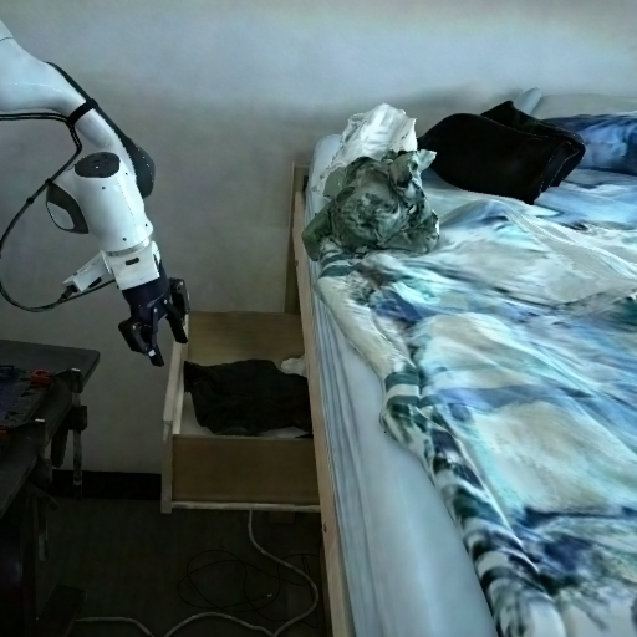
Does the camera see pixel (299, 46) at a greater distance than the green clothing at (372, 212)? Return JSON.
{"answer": true}

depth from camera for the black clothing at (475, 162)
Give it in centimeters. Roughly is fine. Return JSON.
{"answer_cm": 237}

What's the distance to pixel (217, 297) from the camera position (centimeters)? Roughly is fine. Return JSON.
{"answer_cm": 309}

